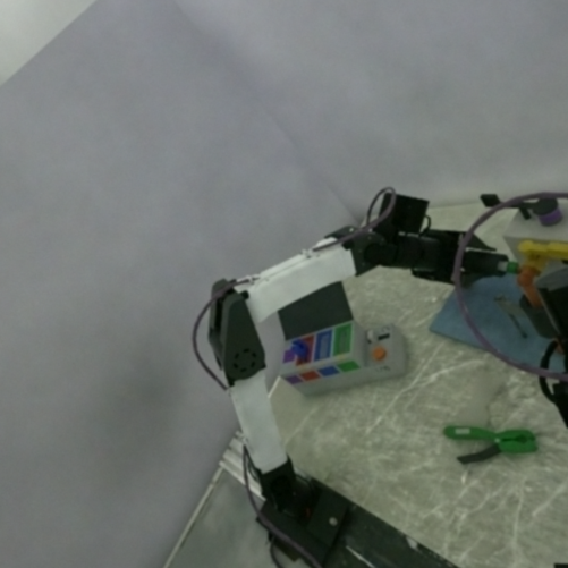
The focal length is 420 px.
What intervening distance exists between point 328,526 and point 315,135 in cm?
87.4

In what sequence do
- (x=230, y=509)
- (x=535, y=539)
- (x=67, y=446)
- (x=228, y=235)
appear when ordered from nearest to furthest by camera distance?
1. (x=535, y=539)
2. (x=67, y=446)
3. (x=230, y=509)
4. (x=228, y=235)

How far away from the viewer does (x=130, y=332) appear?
891 mm

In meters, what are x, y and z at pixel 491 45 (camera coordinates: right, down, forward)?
(0.340, -0.393, 0.696)

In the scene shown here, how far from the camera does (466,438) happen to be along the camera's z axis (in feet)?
2.293

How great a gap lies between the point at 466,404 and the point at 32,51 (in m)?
1.708

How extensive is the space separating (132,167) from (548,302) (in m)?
0.791

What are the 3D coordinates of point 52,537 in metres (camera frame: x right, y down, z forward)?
(-0.449, 0.490, 0.808)

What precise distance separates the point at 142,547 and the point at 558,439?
83.7 cm

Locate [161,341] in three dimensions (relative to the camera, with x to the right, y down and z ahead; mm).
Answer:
(-276, 129, 935)

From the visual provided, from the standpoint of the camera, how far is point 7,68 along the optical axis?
5.252 feet

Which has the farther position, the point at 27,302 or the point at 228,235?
the point at 228,235

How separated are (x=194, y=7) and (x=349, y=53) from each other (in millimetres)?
383

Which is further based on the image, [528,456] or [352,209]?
[352,209]

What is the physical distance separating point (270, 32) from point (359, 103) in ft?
0.806

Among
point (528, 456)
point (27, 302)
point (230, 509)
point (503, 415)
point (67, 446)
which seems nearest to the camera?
point (528, 456)

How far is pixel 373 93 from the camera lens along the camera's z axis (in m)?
0.888

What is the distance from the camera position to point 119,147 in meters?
0.863

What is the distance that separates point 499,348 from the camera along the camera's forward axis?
74.7cm

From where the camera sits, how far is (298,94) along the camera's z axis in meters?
0.993

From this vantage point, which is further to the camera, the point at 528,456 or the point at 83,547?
the point at 83,547

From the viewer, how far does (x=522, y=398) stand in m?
0.688

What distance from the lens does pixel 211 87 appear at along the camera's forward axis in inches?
39.18
